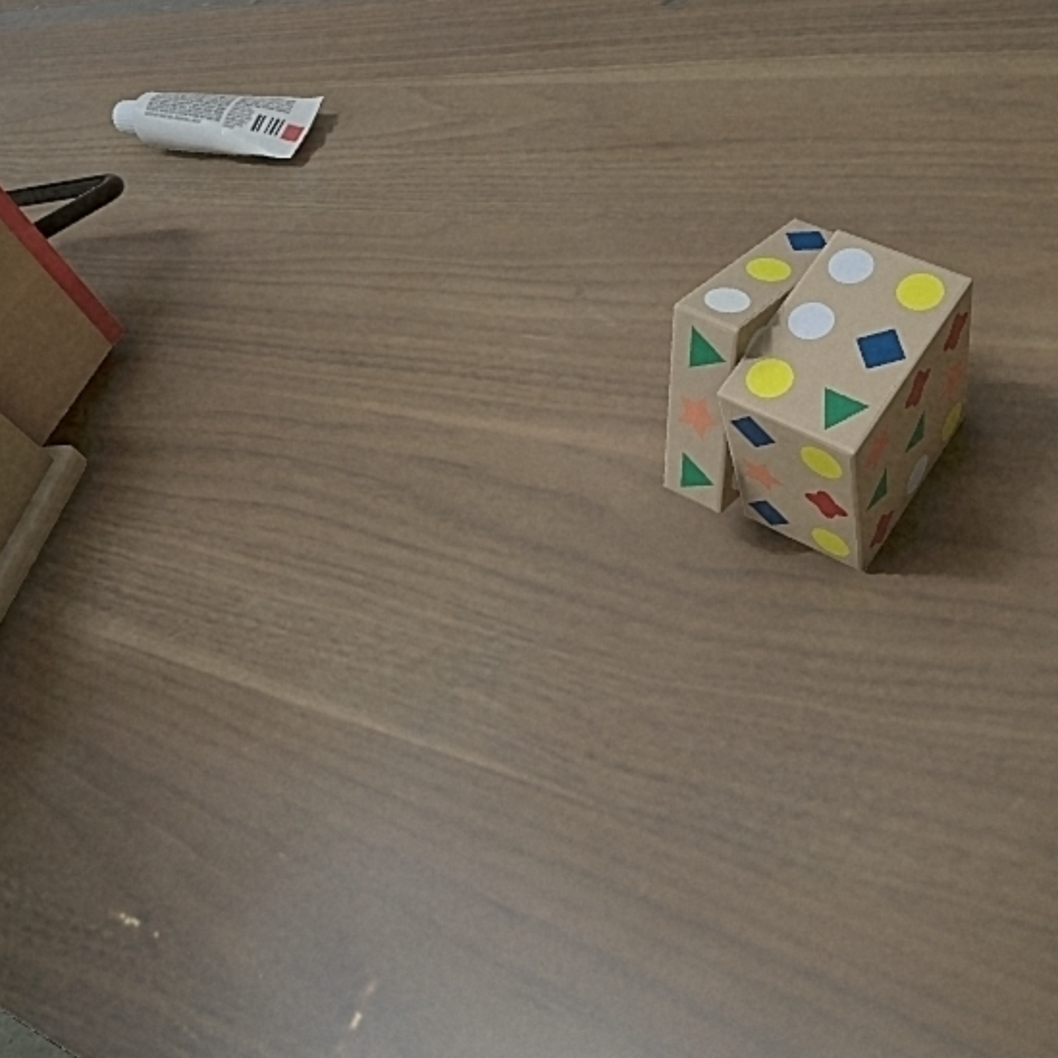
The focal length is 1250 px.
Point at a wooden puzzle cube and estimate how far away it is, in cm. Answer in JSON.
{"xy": [868, 351], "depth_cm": 28.8}
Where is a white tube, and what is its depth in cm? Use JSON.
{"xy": [211, 118], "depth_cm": 56.4}
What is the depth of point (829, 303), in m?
0.297
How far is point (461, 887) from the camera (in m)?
0.314
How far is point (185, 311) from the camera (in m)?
0.513
